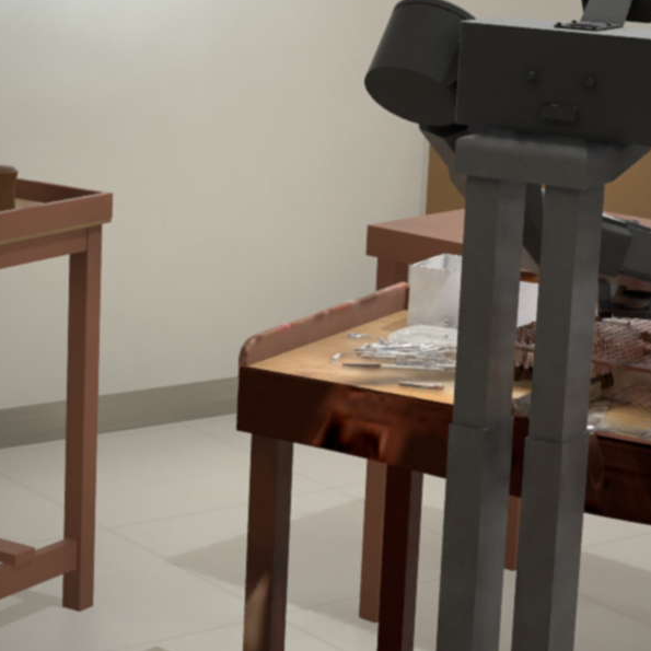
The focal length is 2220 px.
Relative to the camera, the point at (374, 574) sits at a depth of 445 cm.
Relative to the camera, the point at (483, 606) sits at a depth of 255 cm.
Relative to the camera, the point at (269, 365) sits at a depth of 318 cm.
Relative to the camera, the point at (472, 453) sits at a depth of 250 cm.
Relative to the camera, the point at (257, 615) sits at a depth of 324 cm.
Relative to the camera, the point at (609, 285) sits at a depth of 320 cm.
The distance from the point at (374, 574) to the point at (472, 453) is 199 cm.
